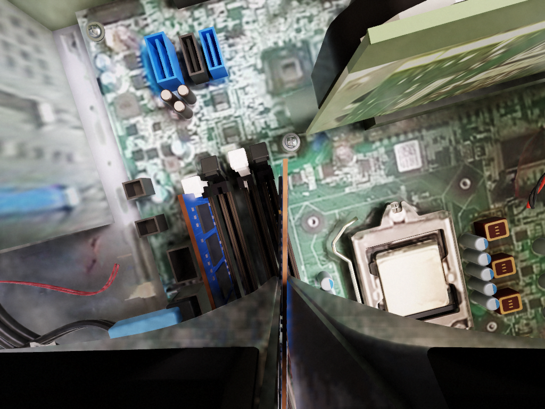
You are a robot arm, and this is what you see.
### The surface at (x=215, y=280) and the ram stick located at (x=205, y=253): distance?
1.2 centimeters

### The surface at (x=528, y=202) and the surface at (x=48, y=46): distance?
23.1 centimeters

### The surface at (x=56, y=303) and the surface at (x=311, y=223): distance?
14.5 centimeters

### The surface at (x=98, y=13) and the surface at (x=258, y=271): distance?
14.0 centimeters

